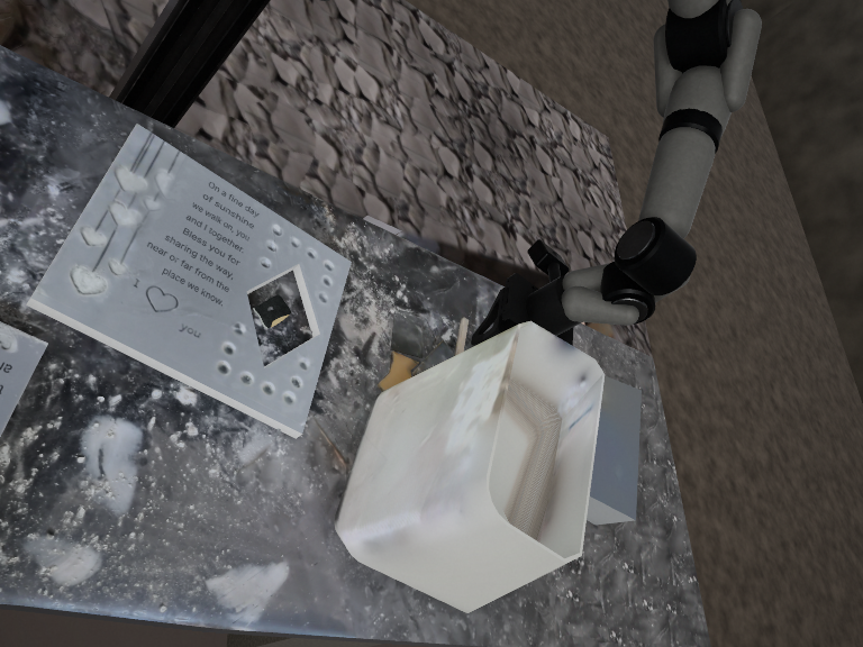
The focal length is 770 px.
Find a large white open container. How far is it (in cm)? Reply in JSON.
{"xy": [430, 467], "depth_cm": 69.9}
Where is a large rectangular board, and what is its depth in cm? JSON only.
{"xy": [183, 233], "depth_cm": 79.2}
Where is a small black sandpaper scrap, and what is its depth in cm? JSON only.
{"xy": [278, 308], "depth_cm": 84.5}
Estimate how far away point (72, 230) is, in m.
0.712
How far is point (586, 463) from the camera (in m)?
0.734
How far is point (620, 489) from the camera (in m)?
1.048
